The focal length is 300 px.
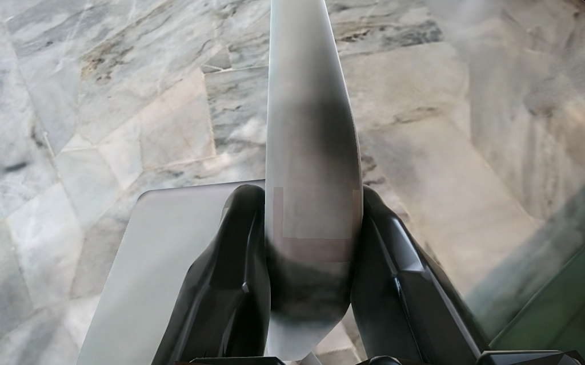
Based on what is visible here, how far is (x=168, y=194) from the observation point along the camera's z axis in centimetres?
54.9

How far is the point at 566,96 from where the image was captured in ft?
3.486

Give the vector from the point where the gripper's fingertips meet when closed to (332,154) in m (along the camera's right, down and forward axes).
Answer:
(0.006, -0.011, -0.036)

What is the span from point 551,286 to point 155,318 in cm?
88.5

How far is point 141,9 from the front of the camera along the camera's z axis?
1.112 m

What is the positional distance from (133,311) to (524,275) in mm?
945

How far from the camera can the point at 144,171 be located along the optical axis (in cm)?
87.4

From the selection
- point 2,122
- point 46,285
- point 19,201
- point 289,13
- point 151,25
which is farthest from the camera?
point 151,25

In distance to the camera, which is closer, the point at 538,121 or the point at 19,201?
the point at 19,201

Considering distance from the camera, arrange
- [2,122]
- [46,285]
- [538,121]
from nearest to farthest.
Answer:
[46,285]
[2,122]
[538,121]

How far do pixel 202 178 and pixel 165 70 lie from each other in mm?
427

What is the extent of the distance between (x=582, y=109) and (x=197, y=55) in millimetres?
1353

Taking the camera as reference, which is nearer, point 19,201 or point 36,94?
point 19,201

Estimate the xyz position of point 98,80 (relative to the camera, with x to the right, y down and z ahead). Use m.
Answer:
(-0.636, -0.334, 0.985)

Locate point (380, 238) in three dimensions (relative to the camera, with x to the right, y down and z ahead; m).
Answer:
(0.019, 0.012, 0.064)

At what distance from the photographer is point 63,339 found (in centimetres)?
70.6

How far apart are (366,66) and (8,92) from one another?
46.16 inches

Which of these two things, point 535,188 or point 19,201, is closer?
point 19,201

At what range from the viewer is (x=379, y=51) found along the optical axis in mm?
1097

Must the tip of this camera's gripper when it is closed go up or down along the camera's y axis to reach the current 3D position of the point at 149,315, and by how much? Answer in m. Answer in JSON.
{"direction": "down", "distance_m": 0.178}

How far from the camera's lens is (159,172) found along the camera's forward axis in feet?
2.871

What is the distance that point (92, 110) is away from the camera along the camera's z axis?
3.086 feet

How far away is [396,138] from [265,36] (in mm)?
596

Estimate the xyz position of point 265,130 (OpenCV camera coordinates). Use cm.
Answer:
(-8.5, -16.3, 94.6)

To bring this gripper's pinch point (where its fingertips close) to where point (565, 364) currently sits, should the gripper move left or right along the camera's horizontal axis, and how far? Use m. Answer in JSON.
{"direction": "right", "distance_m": 0.020}

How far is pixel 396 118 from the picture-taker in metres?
0.989

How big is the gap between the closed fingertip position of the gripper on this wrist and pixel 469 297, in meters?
0.877
